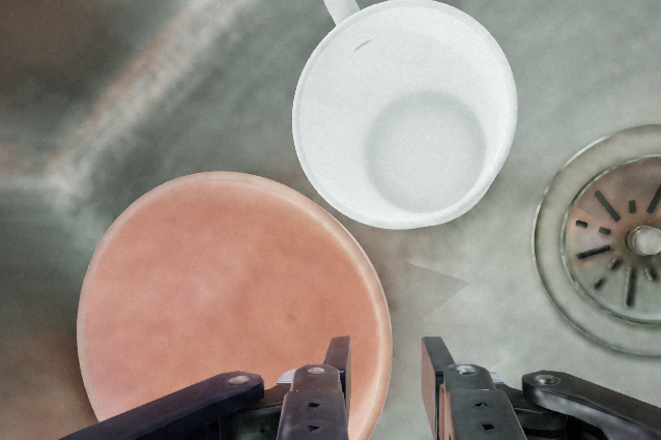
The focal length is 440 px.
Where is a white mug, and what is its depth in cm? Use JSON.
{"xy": [378, 129], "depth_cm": 23.7}
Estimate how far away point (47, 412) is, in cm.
19.4
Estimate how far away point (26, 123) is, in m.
0.240
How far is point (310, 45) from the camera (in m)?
0.250
